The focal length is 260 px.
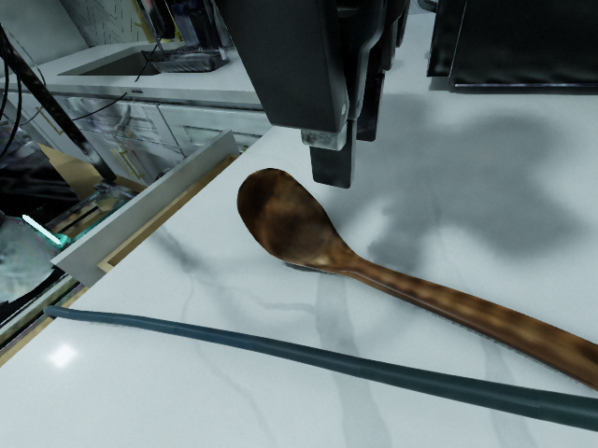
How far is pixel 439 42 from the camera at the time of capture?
0.383 metres

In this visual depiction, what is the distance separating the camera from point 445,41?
1.245ft

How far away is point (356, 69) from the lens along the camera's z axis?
9.1cm

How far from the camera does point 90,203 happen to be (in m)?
0.662

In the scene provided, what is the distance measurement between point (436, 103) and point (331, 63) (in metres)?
0.432

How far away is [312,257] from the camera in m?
0.235

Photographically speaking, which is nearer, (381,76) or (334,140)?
(334,140)

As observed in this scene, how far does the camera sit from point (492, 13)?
1.113 ft

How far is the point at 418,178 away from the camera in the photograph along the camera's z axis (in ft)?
0.976

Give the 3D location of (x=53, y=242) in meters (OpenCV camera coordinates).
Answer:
(-0.479, 0.036, 0.509)

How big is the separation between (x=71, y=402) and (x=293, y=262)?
19.2 centimetres

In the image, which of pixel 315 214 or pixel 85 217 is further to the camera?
pixel 85 217

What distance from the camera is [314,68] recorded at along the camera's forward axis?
0.068 meters

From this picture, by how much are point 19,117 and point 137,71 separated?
134.0 cm

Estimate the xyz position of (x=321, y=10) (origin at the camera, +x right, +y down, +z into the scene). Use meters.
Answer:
(0.005, -0.047, 0.057)

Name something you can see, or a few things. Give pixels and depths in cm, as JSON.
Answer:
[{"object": "cabinet door", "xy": [149, 165], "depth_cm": 117.6}, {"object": "dish rack", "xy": [213, 45], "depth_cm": 79.4}, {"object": "dark brown wooden ladle", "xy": [307, 227], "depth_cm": 25.5}, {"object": "dark cable", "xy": [468, 389], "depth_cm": 9.2}]

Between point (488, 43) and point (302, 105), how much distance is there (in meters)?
0.438

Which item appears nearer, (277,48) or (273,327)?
(277,48)
